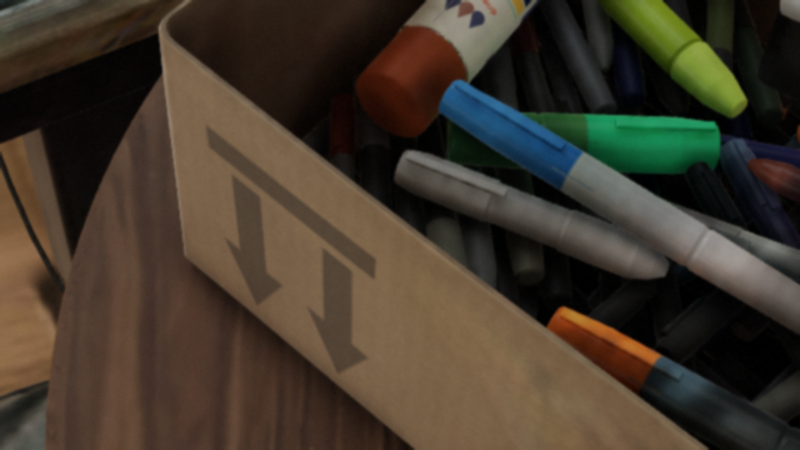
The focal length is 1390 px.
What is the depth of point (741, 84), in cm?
47.7
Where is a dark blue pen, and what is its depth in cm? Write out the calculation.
Location: (759, 195)
Opposite edges: (743, 206), (772, 190)
Size in pixels = sqrt((772 - 743)^2 + (206 - 190)^2) = 33 px
Real size ≈ 1.0 cm
Depth = focal length * real size / size in pixels = 1390 * 1.0 / 33 = 42.1 cm
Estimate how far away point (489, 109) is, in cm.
39.5
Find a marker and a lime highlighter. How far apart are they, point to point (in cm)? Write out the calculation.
Marker: at (495, 133), depth ≈ 39.5 cm
Lime highlighter: at (674, 53), depth ≈ 43.3 cm
Offset across the image ≈ 6.4 cm
Depth offset = 43.3 - 39.5 = 3.8 cm
Distance = sqrt(offset across the image^2 + depth offset^2) = sqrt(6.4^2 + 3.8^2) = 7.4 cm
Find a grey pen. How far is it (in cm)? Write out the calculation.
Location: (489, 199)
Opposite edges: (397, 163), (667, 270)
Size in pixels = sqrt((667 - 397)^2 + (270 - 163)^2) = 290 px
Real size ≈ 8.2 cm
Depth = focal length * real size / size in pixels = 1390 * 8.2 / 290 = 39.3 cm
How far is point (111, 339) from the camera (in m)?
0.422
